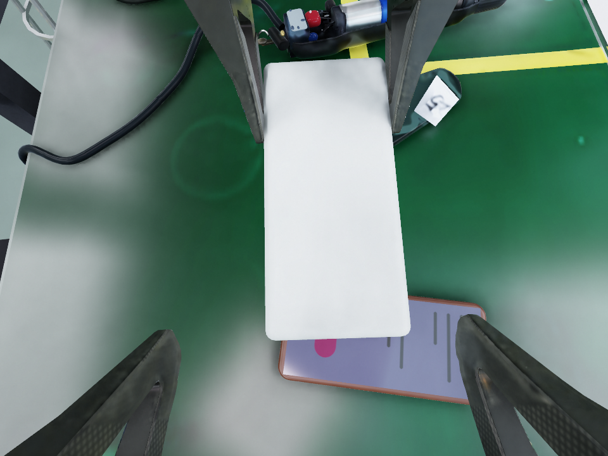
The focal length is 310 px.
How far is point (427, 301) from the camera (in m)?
0.24
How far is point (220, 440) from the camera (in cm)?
22.9
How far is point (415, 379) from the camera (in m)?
0.23
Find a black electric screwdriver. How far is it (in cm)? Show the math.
Position in the image: (357, 31)
Opposite edges: (319, 9), (330, 55)
Size in the image = sqrt((330 - 319)^2 + (55 - 9)^2) = 47 px
True size: about 4.6 cm
Distance = focal length * true size / size in the image = 310 * 4.6 / 47 = 30.3 cm
